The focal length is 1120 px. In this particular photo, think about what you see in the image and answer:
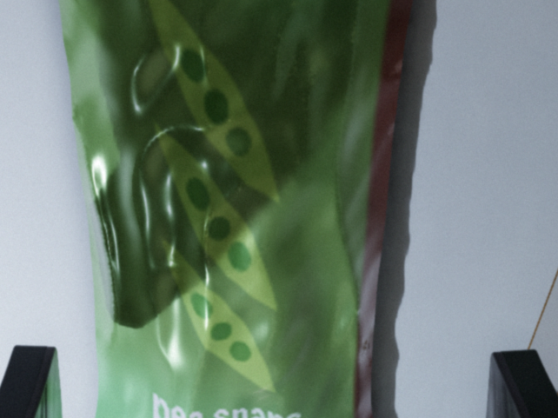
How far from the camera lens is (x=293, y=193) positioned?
0.590ft

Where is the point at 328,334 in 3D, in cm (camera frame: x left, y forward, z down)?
(-0.9, 20.9, 2.3)

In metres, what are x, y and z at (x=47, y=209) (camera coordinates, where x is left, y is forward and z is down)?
(0.042, 0.202, 0.000)

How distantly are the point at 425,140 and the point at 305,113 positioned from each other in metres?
0.03

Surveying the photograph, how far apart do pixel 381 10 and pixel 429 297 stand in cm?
6.9

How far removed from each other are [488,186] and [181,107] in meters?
0.06

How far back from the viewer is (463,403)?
0.24m

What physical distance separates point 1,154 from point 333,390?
7.8 cm

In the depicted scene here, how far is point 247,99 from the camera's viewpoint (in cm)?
16.8

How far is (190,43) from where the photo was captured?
16.3cm

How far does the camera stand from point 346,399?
220 mm

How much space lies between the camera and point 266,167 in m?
0.18

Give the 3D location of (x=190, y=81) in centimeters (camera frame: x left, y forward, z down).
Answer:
(1.3, 16.7, -1.9)

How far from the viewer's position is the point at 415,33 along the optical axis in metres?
0.18

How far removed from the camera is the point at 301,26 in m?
0.16

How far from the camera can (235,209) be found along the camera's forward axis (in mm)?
181

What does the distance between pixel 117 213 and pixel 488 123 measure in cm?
6.6
